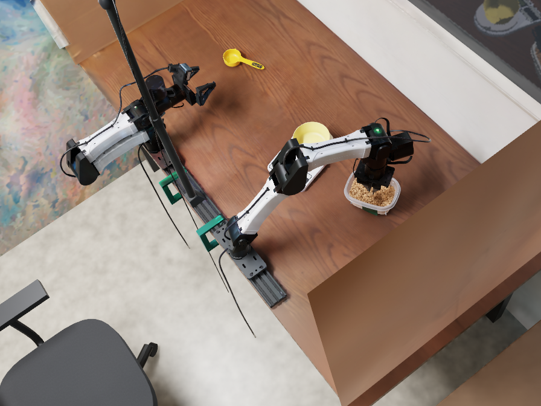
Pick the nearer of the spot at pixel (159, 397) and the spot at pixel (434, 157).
spot at pixel (434, 157)

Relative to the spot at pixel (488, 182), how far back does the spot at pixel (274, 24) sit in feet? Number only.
3.9

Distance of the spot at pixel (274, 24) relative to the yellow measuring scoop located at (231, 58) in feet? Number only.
0.7

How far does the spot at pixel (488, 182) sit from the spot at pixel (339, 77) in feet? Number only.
3.7

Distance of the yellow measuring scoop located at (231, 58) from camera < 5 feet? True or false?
false

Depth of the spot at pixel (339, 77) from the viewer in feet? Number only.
7.6

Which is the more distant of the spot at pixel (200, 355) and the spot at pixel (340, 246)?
spot at pixel (200, 355)

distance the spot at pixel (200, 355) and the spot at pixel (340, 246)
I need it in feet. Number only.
3.2

